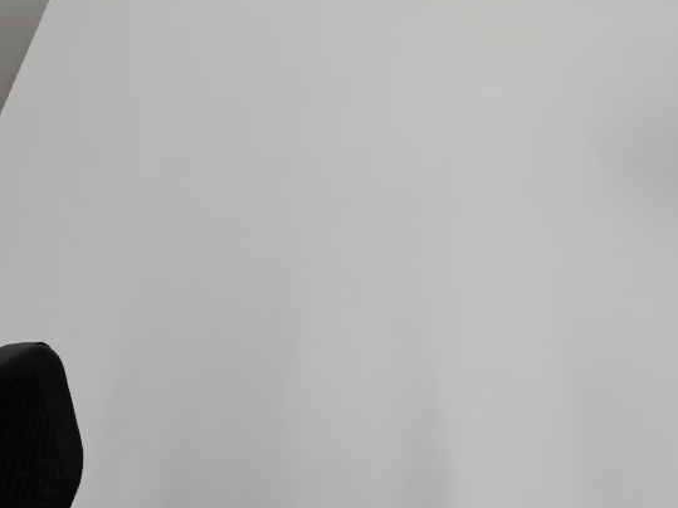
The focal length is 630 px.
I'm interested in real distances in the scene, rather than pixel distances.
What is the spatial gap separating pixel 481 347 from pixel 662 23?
320mm

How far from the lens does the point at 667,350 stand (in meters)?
0.320

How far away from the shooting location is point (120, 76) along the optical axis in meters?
0.495

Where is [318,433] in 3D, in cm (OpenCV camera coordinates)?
(-0.9, 9.1, 32.1)

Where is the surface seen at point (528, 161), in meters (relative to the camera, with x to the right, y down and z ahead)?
(0.126, -0.061, 0.405)

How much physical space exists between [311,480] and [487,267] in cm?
15.4

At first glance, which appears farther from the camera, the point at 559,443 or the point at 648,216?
the point at 648,216

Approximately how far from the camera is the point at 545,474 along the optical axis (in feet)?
0.962

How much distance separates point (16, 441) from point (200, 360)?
11.13 inches

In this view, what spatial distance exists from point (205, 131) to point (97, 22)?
163 mm

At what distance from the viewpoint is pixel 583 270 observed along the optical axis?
0.354 meters

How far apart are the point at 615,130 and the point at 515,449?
0.236m

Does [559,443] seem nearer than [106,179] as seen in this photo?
Yes

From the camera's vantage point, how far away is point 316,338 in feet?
1.151

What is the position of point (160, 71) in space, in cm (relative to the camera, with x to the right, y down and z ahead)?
(-12.9, -13.5, 49.4)

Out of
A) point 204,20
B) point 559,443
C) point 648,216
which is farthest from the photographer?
point 204,20

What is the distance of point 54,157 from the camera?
453 mm

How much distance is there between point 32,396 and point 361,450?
25.3 centimetres

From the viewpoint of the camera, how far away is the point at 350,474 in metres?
0.307

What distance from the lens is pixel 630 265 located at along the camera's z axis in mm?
351

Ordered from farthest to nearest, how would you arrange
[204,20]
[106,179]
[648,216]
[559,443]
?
[204,20] → [106,179] → [648,216] → [559,443]

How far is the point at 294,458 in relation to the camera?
31.5 centimetres
